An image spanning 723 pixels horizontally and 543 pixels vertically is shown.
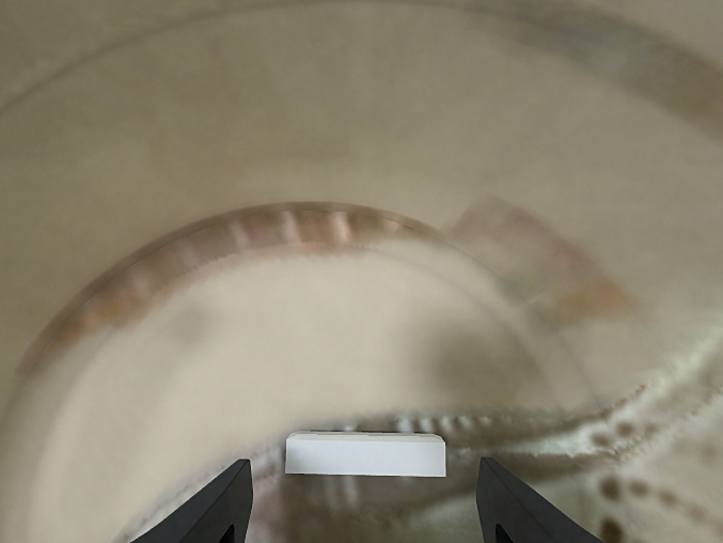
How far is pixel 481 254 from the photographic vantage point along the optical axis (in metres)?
0.125

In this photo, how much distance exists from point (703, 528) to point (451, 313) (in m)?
0.082

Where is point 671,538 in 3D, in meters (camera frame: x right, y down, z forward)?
(0.082, 0.070, 0.103)

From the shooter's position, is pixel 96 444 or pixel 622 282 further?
pixel 96 444

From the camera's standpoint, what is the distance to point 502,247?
116 millimetres

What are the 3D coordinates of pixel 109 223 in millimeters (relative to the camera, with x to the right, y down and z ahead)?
(-70, -13, 110)

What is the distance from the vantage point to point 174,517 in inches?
2.84

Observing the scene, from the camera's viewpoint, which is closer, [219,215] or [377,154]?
[377,154]

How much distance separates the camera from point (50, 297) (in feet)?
0.379

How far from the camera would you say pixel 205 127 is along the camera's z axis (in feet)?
0.299

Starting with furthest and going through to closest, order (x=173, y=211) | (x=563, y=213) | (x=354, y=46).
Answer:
1. (x=173, y=211)
2. (x=563, y=213)
3. (x=354, y=46)

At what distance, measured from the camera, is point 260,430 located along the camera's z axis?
12.9 cm

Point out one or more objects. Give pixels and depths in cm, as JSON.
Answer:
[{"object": "long white brick", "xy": [377, 450], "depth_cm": 12.0}]

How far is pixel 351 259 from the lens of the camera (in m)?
0.137

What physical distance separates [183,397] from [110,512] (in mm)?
42

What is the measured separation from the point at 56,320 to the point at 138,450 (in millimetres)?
49

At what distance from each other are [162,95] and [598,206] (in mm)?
91

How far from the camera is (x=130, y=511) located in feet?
0.411
